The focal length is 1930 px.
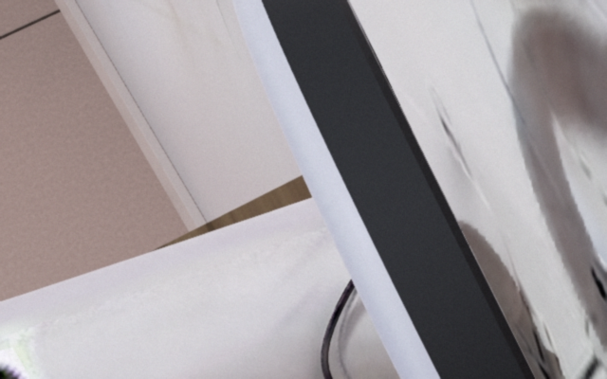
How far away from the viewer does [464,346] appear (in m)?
0.428

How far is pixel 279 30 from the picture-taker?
46.1 centimetres

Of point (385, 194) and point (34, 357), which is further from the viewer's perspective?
point (34, 357)

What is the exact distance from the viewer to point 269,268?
2.391 feet

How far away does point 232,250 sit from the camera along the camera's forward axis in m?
0.735

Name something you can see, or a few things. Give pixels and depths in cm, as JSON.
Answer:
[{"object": "black cable", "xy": [325, 367], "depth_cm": 72.0}]

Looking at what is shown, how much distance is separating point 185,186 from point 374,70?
131.6cm

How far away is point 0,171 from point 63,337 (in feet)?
3.978

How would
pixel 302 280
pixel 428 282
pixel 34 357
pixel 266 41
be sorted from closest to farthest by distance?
pixel 428 282
pixel 266 41
pixel 34 357
pixel 302 280

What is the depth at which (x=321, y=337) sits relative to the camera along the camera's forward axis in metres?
0.724

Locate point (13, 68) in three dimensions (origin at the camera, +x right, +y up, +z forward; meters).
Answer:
(-0.293, 0.122, 1.955)

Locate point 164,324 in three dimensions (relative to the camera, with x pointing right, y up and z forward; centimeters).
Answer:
(-5.1, -4.9, 70.3)

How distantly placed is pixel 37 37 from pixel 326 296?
4.239ft

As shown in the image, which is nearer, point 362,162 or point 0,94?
point 362,162

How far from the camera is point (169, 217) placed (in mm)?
1824

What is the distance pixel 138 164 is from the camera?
73.40 inches

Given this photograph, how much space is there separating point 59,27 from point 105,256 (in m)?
0.292

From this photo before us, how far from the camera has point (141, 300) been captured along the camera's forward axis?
2.323ft
